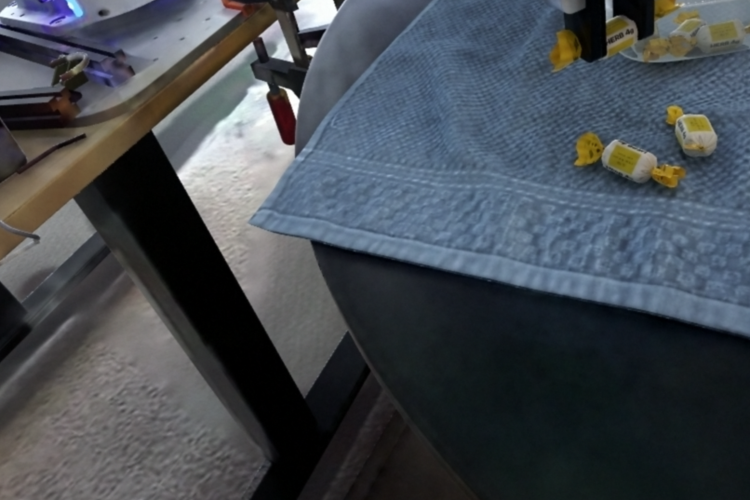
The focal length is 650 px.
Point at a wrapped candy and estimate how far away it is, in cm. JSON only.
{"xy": [634, 159], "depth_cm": 30.8}
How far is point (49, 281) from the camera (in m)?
1.493
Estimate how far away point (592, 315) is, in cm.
27.1
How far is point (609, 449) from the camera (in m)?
0.227
